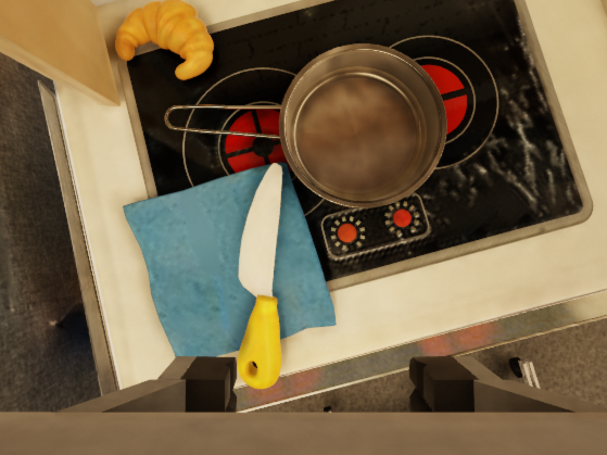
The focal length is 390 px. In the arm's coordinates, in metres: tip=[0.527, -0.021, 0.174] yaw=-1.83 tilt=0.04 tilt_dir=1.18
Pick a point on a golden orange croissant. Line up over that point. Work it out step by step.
Golden orange croissant: at (180, 38)
Spot straight below the gripper: (313, 288)
Offset right in the image ≈ -0.083 m
Offset up in the image ≈ 0.158 m
Image right, in the arm's axes = (cos(yaw), sin(yaw)) = (cos(-1.83), sin(-1.83)) = (-0.256, -0.967)
Image up, in the arm's axes = (-sin(yaw), cos(yaw)) = (0.967, -0.256)
Move = offset right × image right + offset up × image up = -0.083 × (-0.256, -0.967) + 0.158 × (0.967, -0.256) = (0.174, 0.040) m
Goal = tip + move = (0.527, -0.021) + (0.174, 0.040) = (0.701, 0.019) m
Length of the move = √(0.174² + 0.040²) = 0.179 m
Lined up to begin with (within 0.02 m)? 0.179 ≥ 0.02, so no
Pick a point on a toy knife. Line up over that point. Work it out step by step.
Toy knife: at (269, 361)
Spot straight below the gripper: (313, 288)
Offset right in the image ≈ -0.027 m
Offset up in the image ≈ -0.041 m
Image right, in the arm's axes = (cos(yaw), sin(yaw)) = (cos(-1.83), sin(-1.83)) = (-0.256, -0.967)
Image up, in the arm's axes = (-sin(yaw), cos(yaw)) = (0.967, -0.256)
Move = offset right × image right + offset up × image up = -0.027 × (-0.256, -0.967) + (-0.041) × (0.967, -0.256) = (-0.033, 0.037) m
Goal = tip + move = (0.527, -0.021) + (-0.033, 0.037) = (0.494, 0.016) m
Length of the move = √((-0.033)² + 0.037²) = 0.050 m
Lined up to begin with (within 0.02 m)? 0.050 ≥ 0.02, so no
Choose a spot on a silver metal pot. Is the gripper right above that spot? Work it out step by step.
Silver metal pot: at (365, 147)
Spot straight below the gripper: (313, 288)
Offset right in the image ≈ 0.034 m
Offset up in the image ≈ 0.091 m
Image right, in the arm's axes = (cos(yaw), sin(yaw)) = (cos(-1.83), sin(-1.83)) = (-0.256, -0.967)
Image up, in the arm's axes = (-sin(yaw), cos(yaw)) = (0.967, -0.256)
Move = offset right × image right + offset up × image up = 0.034 × (-0.256, -0.967) + 0.091 × (0.967, -0.256) = (0.079, -0.056) m
Goal = tip + move = (0.527, -0.021) + (0.079, -0.056) = (0.606, -0.077) m
Length of the move = √(0.079² + (-0.056)²) = 0.097 m
Lined up (within 0.02 m)? 0.097 ≥ 0.02, so no
